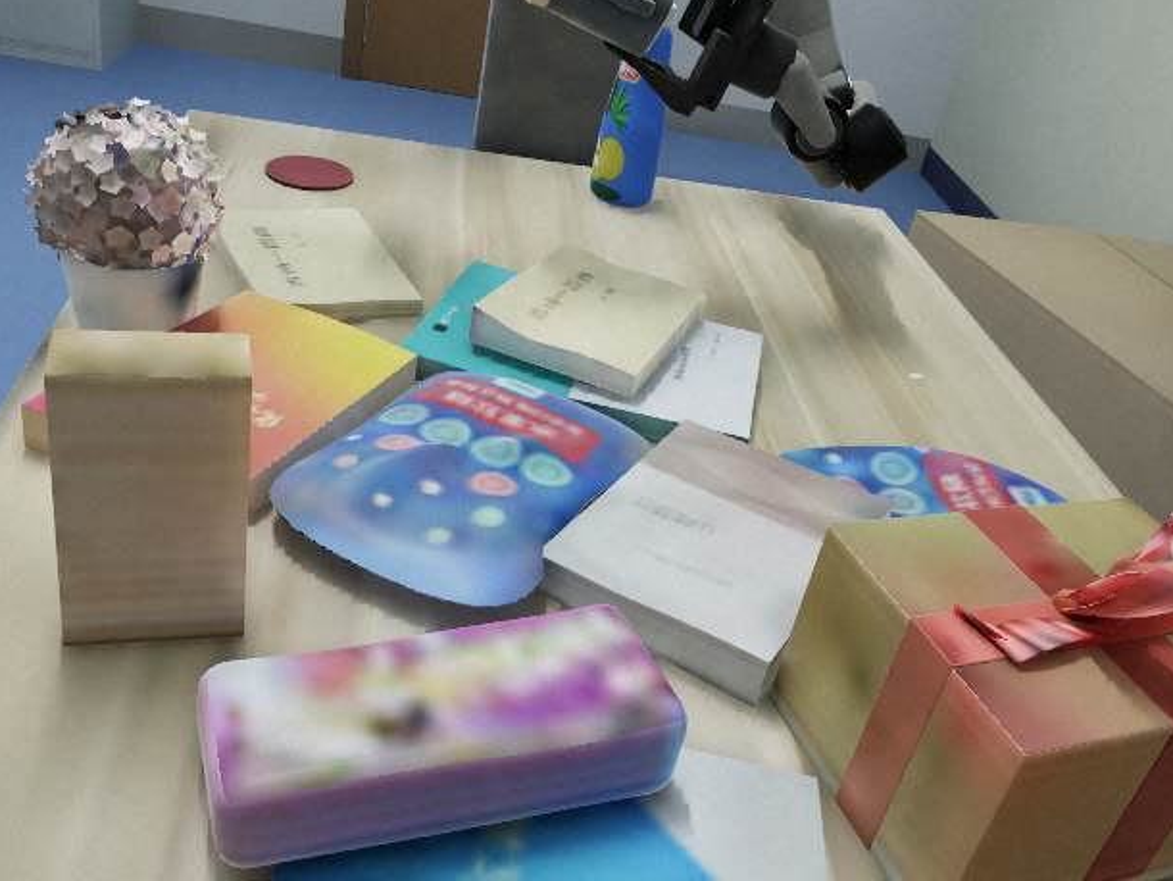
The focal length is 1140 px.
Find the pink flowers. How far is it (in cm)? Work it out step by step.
Location: (122, 208)
Edge pixels: (38, 233), (219, 202)
Size in the image = √((219 - 38)² + (233 - 202)²) = 184 px
Physical size ≈ 11.8 cm
Depth = focal length · physical size / size in the image = 1140 · 11.8 / 184 = 73.1 cm
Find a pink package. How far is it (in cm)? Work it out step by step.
Location: (285, 724)
Edge pixels: (204, 770), (678, 696)
Size in the image = √((678 - 204)² + (770 - 696)²) = 480 px
Physical size ≈ 21.2 cm
Depth = focal length · physical size / size in the image = 1140 · 21.2 / 480 = 50.4 cm
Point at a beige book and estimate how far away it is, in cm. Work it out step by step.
Location: (581, 333)
Edge pixels: (502, 285), (674, 345)
Size in the image = √((674 - 502)² + (345 - 285)²) = 182 px
Physical size ≈ 14.8 cm
Depth = focal length · physical size / size in the image = 1140 · 14.8 / 182 = 92.7 cm
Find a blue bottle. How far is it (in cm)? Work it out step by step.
Location: (623, 183)
Edge pixels: (600, 129), (661, 142)
Size in the image = √((661 - 600)² + (142 - 129)²) = 62 px
Physical size ≈ 6.9 cm
Depth = focal length · physical size / size in the image = 1140 · 6.9 / 62 = 126.9 cm
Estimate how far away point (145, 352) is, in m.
0.53
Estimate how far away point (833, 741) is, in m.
0.58
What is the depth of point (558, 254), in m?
1.00
